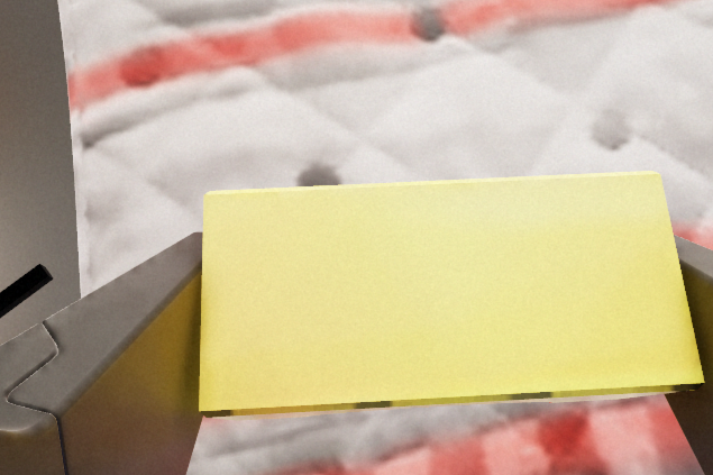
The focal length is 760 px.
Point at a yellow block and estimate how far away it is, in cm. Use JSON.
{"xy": [603, 319], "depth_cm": 9.2}
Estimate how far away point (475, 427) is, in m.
0.144
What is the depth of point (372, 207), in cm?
9.6
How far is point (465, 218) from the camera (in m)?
0.096
